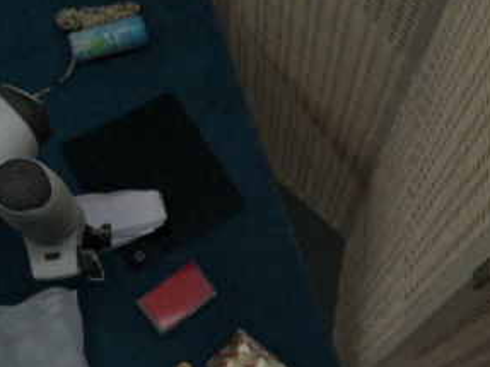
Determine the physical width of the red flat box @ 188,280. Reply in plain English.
Close to 0.2 ft.
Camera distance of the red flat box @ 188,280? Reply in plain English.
4.3 ft from the camera.
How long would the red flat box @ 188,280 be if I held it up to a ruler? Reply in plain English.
It's about 0.4 ft long.
